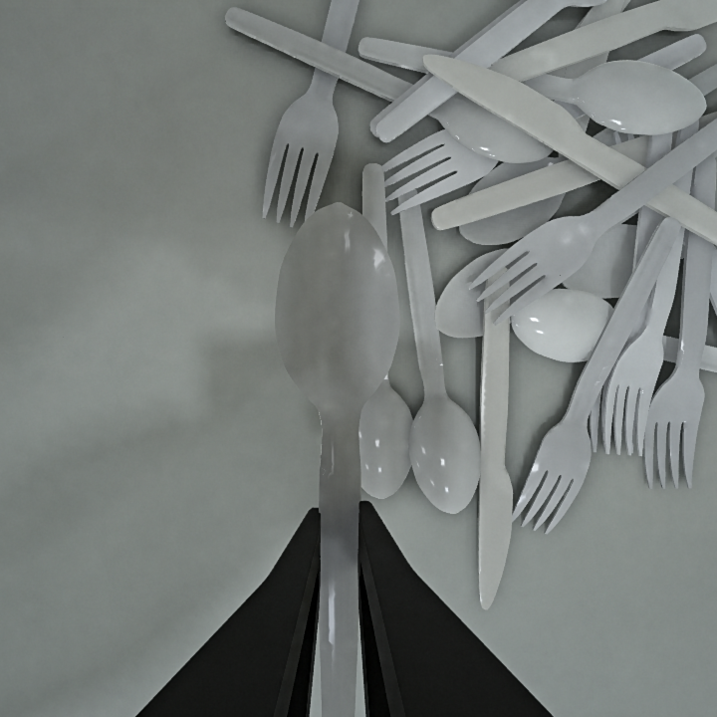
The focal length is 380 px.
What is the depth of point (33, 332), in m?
0.170
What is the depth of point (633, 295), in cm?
16.9
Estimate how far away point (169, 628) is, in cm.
18.2
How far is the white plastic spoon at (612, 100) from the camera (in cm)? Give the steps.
Physical size ~ 2.9 cm
Edge pixels: (609, 128), (618, 60)
Size in pixels = sqrt((618 - 609)**2 + (128 - 60)**2) = 69 px
Distance = focal length * physical size / size in pixels = 380 * 2.9 / 69 = 16.0 cm
